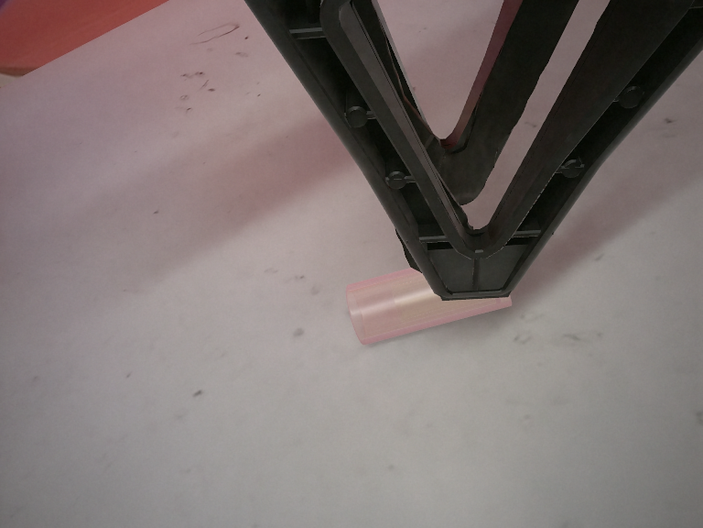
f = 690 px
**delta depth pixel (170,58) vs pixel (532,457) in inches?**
9.7in

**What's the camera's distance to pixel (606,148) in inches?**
3.9in

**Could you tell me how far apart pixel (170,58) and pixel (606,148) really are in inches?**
12.9in

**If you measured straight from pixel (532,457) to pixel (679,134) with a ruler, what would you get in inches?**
4.3in

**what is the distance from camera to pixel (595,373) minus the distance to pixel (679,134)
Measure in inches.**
-1.9in

